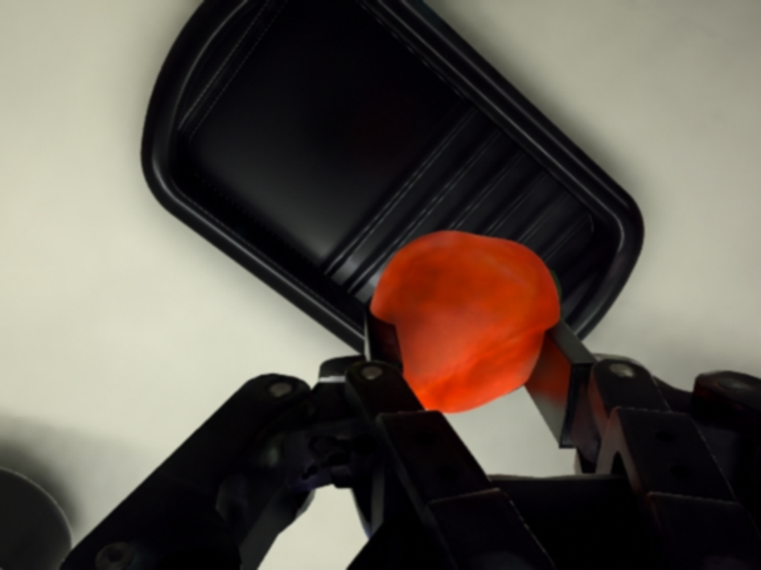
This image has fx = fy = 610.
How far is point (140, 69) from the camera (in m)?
0.313
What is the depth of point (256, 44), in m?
0.305
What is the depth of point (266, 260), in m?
0.317
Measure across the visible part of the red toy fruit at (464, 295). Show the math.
Actual size ≈ 4.7 cm
Opposite edges: (433, 232), (512, 390)
Size in the image = √((512 - 433)² + (390 - 232)²) = 177 px
